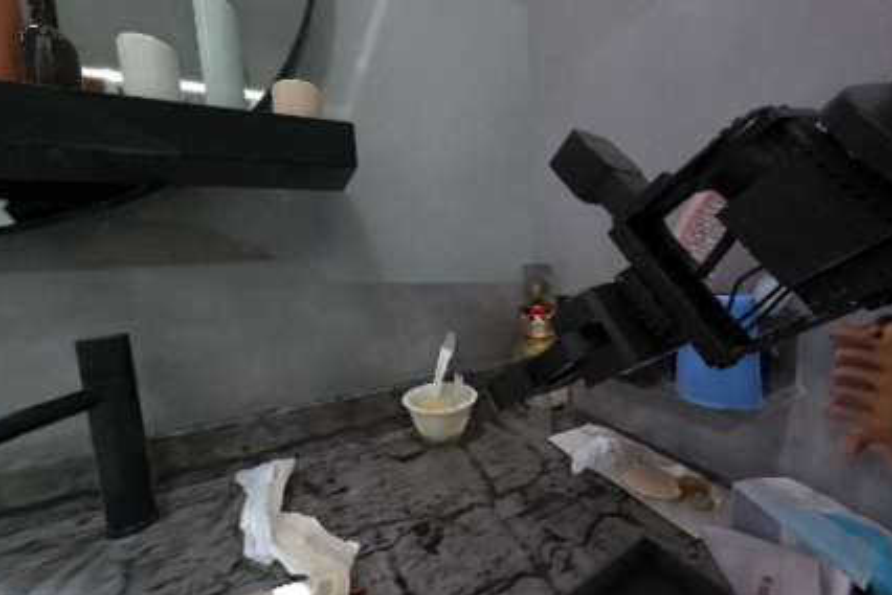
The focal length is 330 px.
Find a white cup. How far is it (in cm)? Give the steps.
Position in the image: (438, 430)
Edges: (420, 431), (462, 377)
Span in the image = sqrt((462 - 420)^2 + (431 - 377)^2) = 68 px
Actual span: about 10.0 cm
Distance = focal length * actual span / span in the image = 330 * 10.0 / 68 = 48.5 cm
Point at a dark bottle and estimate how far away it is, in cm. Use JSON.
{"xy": [61, 70], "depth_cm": 26.9}
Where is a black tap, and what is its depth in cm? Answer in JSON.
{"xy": [103, 405], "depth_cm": 32.1}
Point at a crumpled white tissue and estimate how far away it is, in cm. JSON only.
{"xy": [266, 535], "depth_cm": 30.4}
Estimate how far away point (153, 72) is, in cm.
30.4
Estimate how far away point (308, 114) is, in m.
0.357
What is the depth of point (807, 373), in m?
0.305
